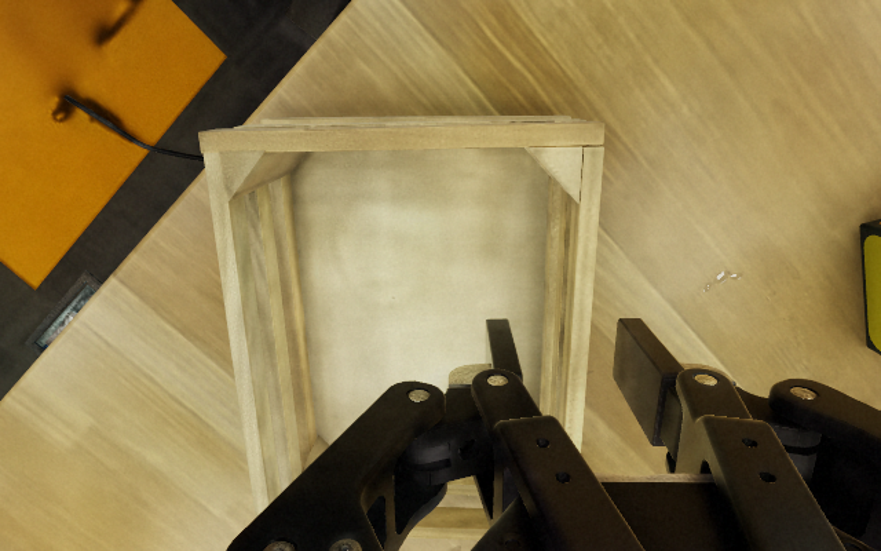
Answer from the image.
- In this picture, point (75, 485) is left of the gripper or right?
- Left, as far as I can tell.
- How much further along its pointing direction must the tool tip go to reach the level of point (428, 115)?
- 1.9 inches in the pointing direction.
- Is the gripper currently to the right of point (752, 154), so that it must move left?
- No
- Would the tool's pointing direction hit within 1.8 inches of point (428, 115)?
- No
- how far do the fingers have to go forward to get to point (75, 485)
- About 1.9 inches.
- Measured only along the gripper's pointing direction, how far away from the fingertips is point (752, 154)?
- 1.8 inches in the pointing direction.
